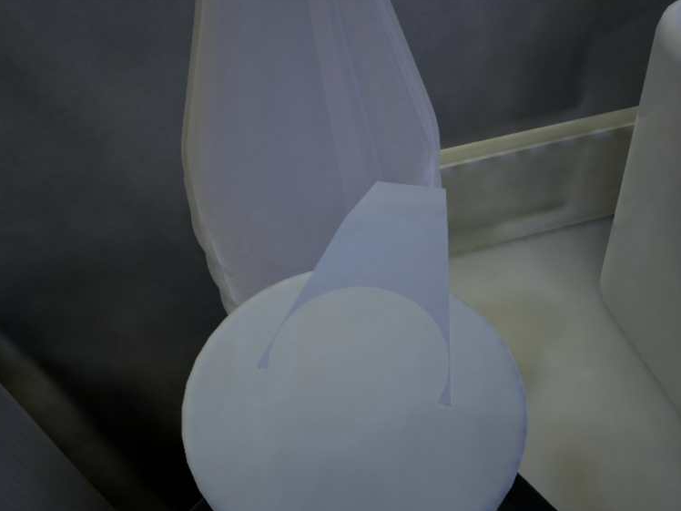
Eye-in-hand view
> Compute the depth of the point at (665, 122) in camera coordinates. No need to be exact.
approximately 8in
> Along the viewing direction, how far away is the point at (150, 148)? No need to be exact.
approximately 9in
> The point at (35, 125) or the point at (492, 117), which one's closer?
the point at (35, 125)
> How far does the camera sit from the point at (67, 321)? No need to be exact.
approximately 11in
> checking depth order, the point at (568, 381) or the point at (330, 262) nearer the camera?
the point at (330, 262)
